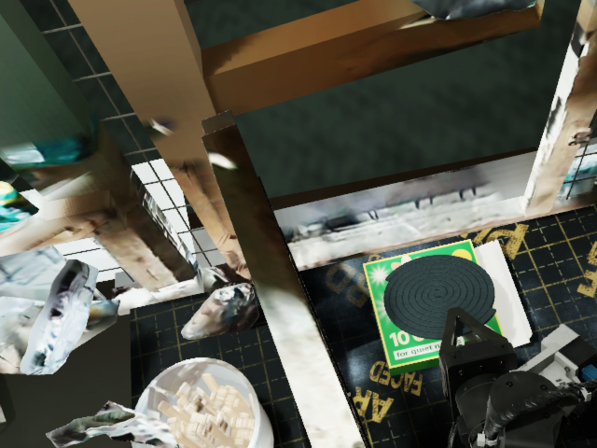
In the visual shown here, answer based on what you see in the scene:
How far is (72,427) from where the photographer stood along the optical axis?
1.635 ft

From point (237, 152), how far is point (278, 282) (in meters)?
0.119

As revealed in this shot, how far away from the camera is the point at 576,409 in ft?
2.101

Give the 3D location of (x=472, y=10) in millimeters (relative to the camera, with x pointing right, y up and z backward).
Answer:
(128, 157, -513)

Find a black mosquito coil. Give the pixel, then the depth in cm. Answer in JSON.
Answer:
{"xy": [457, 286], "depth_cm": 79.1}

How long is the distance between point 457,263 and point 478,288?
0.158 feet

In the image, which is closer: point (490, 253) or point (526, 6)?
point (526, 6)

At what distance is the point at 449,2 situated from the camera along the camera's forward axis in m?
0.507

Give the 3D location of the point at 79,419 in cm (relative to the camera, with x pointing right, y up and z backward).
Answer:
(-15.6, -14.0, -49.9)

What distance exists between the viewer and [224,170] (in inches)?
21.54

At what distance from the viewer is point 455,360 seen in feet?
2.121

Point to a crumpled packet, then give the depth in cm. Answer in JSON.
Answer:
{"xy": [76, 430], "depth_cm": 49.6}

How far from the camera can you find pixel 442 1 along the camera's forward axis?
0.506 metres

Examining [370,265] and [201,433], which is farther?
[370,265]

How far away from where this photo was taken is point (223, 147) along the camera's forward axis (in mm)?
558

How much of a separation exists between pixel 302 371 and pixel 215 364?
0.290 m

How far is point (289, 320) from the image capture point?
479 millimetres

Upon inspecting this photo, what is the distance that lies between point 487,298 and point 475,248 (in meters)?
0.116

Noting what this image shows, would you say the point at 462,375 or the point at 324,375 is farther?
the point at 462,375
